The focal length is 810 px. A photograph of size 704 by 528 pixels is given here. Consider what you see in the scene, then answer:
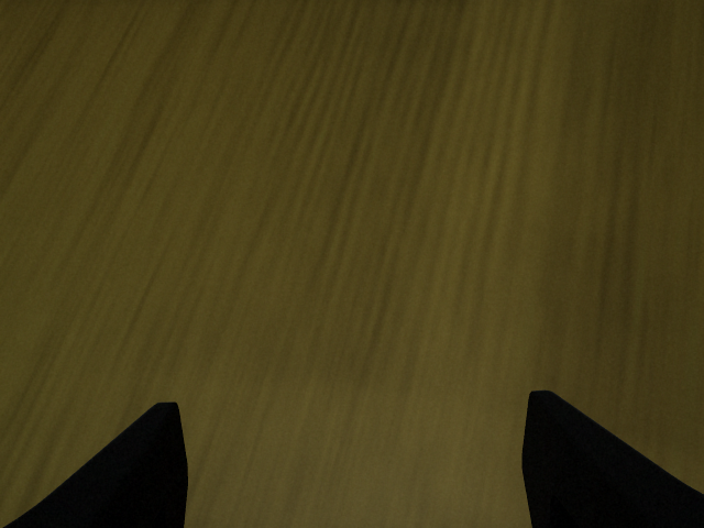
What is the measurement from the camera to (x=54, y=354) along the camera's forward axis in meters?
0.20

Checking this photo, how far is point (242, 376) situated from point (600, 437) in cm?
11.5

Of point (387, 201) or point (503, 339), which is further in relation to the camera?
point (387, 201)

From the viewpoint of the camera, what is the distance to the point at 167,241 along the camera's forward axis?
216 millimetres

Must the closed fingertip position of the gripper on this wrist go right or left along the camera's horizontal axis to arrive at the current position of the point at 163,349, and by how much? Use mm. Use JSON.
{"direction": "left", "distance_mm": 47}

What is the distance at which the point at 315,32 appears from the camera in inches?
9.85

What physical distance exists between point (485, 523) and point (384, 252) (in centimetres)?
7.1

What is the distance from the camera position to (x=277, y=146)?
0.751ft

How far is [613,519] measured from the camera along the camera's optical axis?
0.269 ft

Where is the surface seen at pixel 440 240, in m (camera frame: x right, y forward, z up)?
(0.023, 0.209, 0.006)

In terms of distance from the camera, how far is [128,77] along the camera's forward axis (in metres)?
0.25

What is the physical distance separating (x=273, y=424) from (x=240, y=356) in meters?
0.02

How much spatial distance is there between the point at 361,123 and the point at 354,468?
0.10 metres

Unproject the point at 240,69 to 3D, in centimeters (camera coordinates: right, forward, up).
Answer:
(-3.4, 24.5, 5.8)

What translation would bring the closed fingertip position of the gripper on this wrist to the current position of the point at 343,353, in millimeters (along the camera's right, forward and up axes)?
(-2, 80, 2)

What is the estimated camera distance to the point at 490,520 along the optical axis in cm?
17.3

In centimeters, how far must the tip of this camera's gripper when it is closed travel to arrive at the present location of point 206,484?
7.8

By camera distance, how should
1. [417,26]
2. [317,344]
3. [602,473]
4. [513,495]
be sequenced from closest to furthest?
[602,473]
[513,495]
[317,344]
[417,26]

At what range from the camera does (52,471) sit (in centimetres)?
18.7

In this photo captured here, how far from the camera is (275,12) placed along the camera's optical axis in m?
0.26

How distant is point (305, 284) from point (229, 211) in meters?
0.03

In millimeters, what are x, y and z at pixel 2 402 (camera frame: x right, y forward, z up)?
(-84, 196, -33)

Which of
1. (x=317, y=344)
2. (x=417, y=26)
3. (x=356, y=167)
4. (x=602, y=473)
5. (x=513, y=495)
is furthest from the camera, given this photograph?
(x=417, y=26)

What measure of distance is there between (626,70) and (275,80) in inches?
4.00

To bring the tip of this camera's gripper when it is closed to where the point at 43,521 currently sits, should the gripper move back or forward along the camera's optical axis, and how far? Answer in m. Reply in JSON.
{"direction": "back", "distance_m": 0.040}

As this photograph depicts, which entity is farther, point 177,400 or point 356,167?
point 356,167

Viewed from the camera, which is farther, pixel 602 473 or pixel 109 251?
pixel 109 251
